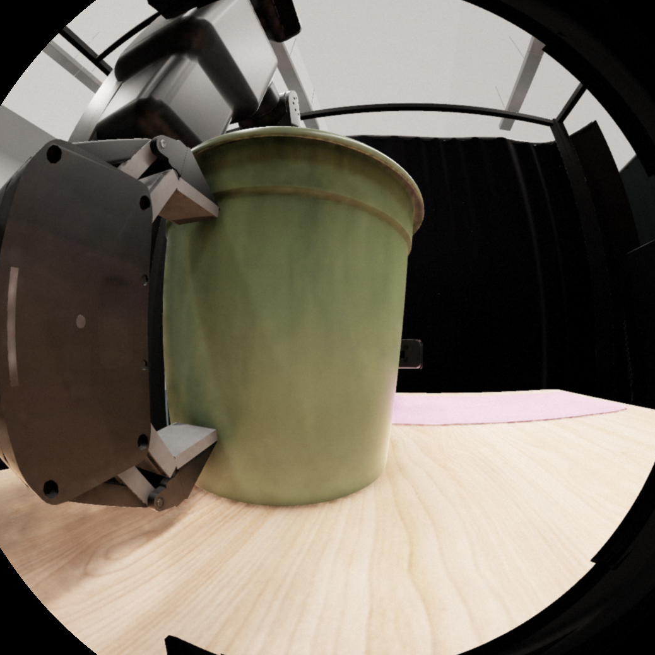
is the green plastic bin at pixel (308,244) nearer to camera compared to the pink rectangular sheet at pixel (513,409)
Yes
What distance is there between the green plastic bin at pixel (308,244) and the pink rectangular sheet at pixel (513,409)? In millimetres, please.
Roughly 379 millimeters
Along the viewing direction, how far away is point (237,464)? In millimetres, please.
Roughly 131 millimeters
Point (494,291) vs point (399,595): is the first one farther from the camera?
Yes
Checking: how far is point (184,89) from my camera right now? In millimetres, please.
Roughly 256 millimeters
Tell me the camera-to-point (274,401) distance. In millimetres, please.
Roughly 131 millimeters
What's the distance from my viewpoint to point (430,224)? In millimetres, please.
Roughly 1553 millimeters
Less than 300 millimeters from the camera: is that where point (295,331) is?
Yes
